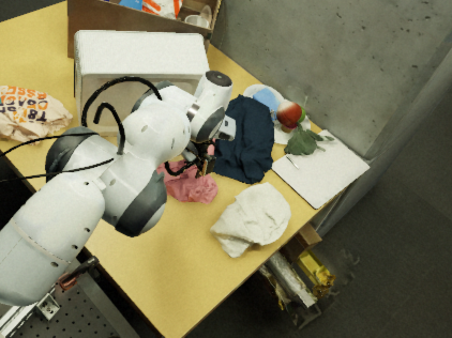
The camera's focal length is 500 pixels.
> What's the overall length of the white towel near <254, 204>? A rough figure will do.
23cm
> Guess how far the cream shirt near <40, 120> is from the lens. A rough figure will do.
148cm
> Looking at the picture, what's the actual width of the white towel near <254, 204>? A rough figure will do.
15cm
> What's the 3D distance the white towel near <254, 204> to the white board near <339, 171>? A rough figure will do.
38cm
